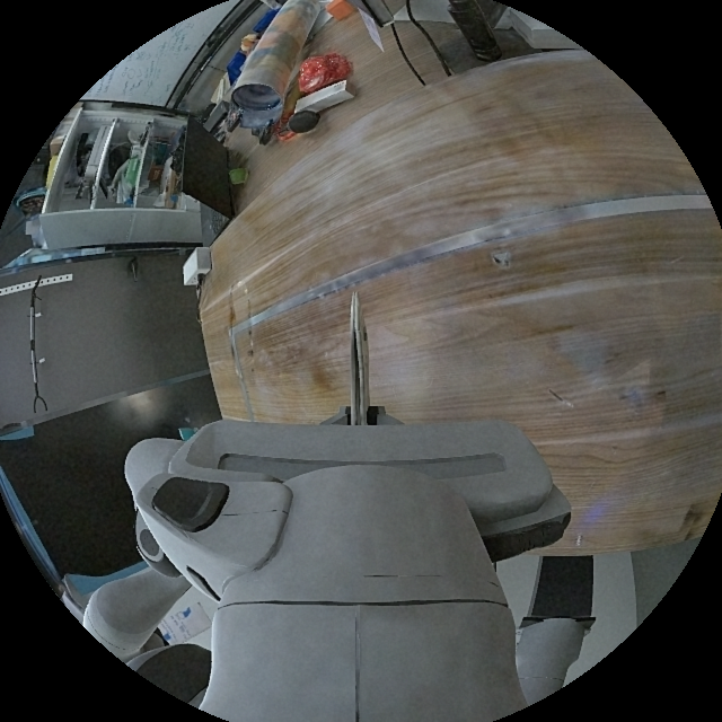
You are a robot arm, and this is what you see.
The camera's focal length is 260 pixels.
### For my depth test, please say which of the white power socket box seen at (199, 258) and the black laptop seen at (196, 167) is the farther object.
[a] the black laptop
[b] the white power socket box
b

### Is it the case that the large mottled tube seen at (258, 94) lies farther from the camera than pixel (99, 430)?
[a] No
[b] Yes
a

### Depth check: is the white small box seen at (319, 98) in front of pixel (635, 389) from the camera's point of view?
[a] No
[b] Yes
a

### distance camera pixel (236, 132)
[a] 113.6 cm
[b] 27.7 cm
[c] 56.1 cm
c

### distance camera pixel (320, 450)
[a] 8.2 cm
[b] 5.3 cm
[c] 12.7 cm
[d] 3.4 cm
c

### Can you tell how far pixel (403, 108) is from the camera?
[a] 64.3 cm
[b] 25.9 cm
[c] 16.4 cm
[d] 40.8 cm
b

### how far away is the black laptop seen at (196, 167) from the white power socket box seen at (199, 258)
[a] 25.7 cm
[b] 15.6 cm
a

### I need the actual distance from pixel (320, 450) to the large mottled tube seen at (258, 94), not the on-screen one.
[a] 78.7 cm
[b] 37.1 cm
[c] 17.5 cm
a

